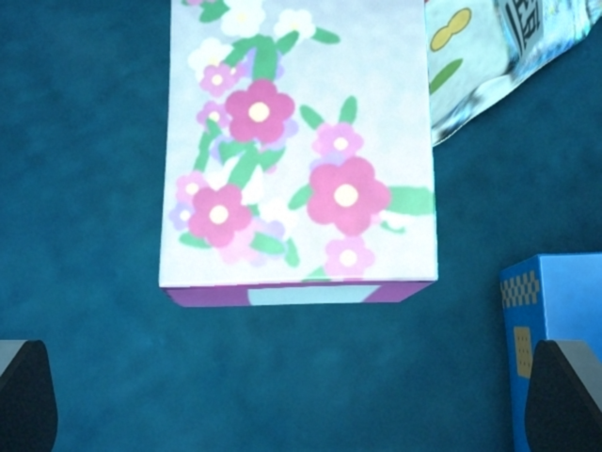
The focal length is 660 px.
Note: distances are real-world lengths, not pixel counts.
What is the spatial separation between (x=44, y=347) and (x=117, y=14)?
0.243 meters

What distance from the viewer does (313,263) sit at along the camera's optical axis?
137 mm

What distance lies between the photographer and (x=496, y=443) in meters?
0.277

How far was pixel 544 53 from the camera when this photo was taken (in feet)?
0.936

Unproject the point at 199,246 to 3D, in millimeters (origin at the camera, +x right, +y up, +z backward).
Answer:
(-21, -4, -138)

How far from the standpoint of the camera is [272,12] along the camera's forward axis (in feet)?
0.487

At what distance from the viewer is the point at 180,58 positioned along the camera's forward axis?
146 millimetres

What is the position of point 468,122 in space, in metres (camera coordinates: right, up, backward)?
(0.078, 0.048, -0.308)

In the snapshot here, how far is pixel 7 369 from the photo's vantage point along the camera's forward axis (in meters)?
0.103

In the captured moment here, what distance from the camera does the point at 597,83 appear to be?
0.312m

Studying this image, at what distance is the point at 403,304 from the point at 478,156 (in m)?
0.077

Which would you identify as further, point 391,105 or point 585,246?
point 585,246

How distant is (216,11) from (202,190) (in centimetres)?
4.2

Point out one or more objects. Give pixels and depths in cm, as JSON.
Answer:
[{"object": "pink floral box", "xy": [335, 189], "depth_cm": 14.0}]

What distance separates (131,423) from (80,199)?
0.102 m

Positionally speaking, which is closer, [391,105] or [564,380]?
[564,380]

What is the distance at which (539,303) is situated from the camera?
0.798 ft

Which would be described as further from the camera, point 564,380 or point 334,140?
point 334,140
